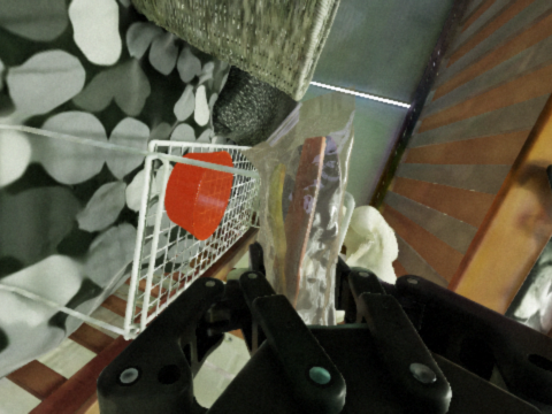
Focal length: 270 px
**Question:** Not the pixel distance, the real one: how far is the white wire shelf rack at (x=143, y=322) from the surface at (x=282, y=361)? Measure in millimetres. Digits only.
**Answer:** 301

**Question:** Report the point-to-point distance between the surface at (x=98, y=367) and the surface at (x=236, y=274). Measure in millimetres. Digits only.
**Answer:** 450

**Question:** distance the surface at (x=220, y=289) and the surface at (x=30, y=383)
Measure in millimetres. Digits only.
**Answer:** 472

**Question:** I want to know how far the white wire shelf rack at (x=143, y=322) is from the camera. Measure in millimetres. Digits only.
**Answer:** 307

**Question:** Tell me how far into the scene the surface at (x=220, y=289) sits, measured from the camera. Measure in millimetres. Digits only.
**Answer:** 107

